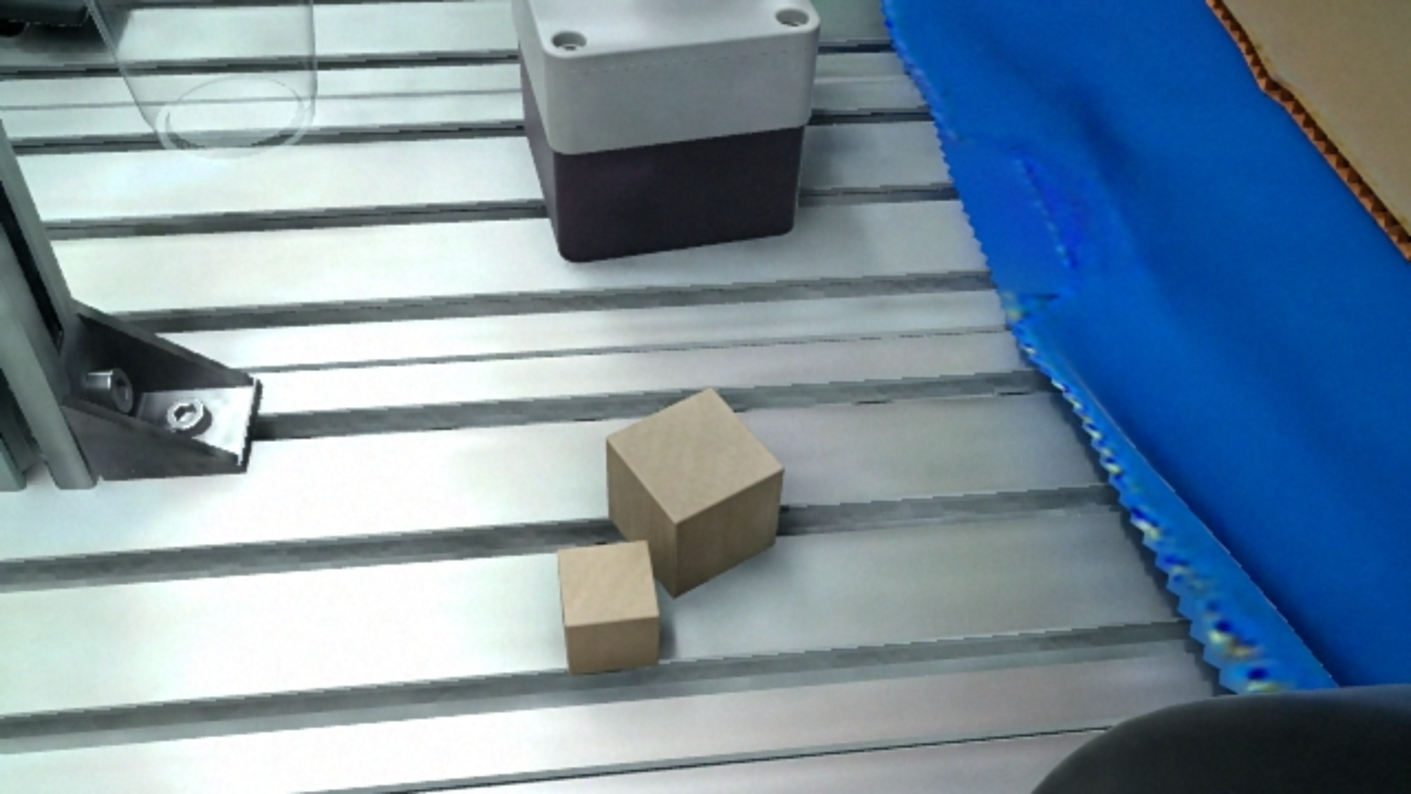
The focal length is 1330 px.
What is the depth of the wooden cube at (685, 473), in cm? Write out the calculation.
Real size ~ 4.0 cm
Endpoints: (654, 415), (736, 566)
Size in pixels = sqrt((736 - 654)**2 + (566 - 415)**2) = 172 px
Distance = focal length * real size / size in pixels = 1330 * 4.0 / 172 = 30.9 cm
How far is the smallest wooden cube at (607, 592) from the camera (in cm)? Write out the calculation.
Real size ~ 2.7 cm
Endpoints: (603, 545), (616, 670)
Size in pixels = sqrt((616 - 603)**2 + (670 - 545)**2) = 126 px
Distance = focal length * real size / size in pixels = 1330 * 2.7 / 126 = 28.5 cm
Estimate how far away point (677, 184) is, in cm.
36.1
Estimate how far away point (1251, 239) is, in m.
0.391
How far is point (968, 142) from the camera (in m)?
0.418
